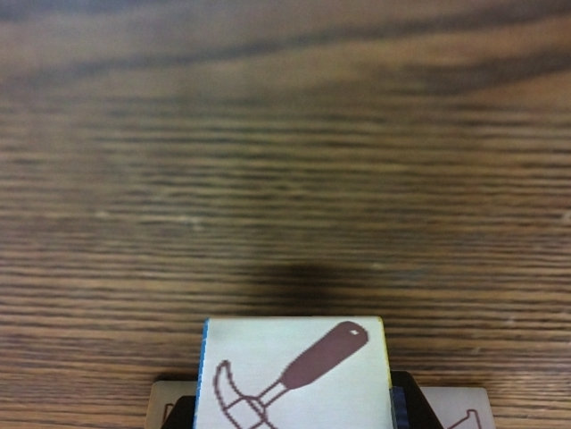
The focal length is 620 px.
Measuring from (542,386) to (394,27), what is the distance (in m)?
0.125

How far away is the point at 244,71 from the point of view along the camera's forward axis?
4.32 inches

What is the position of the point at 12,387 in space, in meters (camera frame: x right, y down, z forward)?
(-0.081, 0.051, 0.183)

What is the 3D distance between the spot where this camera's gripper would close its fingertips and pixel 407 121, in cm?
5.6

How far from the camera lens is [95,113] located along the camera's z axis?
11.6 cm

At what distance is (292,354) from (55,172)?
0.205 feet

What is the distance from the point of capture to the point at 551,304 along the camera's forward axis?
0.154 metres

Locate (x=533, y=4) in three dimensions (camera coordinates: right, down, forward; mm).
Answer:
(40, -34, 101)

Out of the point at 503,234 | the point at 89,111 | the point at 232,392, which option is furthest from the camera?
the point at 503,234

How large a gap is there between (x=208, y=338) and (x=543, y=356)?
10.9cm

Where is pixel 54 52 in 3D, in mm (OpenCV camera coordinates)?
(-40, -28, 107)

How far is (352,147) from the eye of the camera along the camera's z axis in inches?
4.77

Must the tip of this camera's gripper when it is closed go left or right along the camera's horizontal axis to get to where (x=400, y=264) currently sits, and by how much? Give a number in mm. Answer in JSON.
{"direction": "right", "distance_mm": 25}

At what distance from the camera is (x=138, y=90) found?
0.113 metres

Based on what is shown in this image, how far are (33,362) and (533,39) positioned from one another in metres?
0.150

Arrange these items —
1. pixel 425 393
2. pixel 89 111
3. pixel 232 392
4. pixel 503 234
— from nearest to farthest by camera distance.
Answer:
pixel 232 392 → pixel 89 111 → pixel 503 234 → pixel 425 393

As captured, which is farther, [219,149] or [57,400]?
[57,400]

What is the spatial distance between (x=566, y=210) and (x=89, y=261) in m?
0.107

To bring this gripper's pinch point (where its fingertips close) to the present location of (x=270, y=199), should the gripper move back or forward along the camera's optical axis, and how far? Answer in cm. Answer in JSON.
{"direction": "forward", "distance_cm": 2.2}

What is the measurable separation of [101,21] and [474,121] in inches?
2.72

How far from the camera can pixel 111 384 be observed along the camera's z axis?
0.595 ft

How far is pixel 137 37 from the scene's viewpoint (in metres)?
0.105

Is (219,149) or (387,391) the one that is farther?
(219,149)

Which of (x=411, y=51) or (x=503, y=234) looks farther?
(x=503, y=234)

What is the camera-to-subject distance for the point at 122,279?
0.149 metres

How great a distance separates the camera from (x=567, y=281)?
5.83 inches

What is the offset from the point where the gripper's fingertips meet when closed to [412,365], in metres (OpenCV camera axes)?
(0.034, 0.008, 0.064)
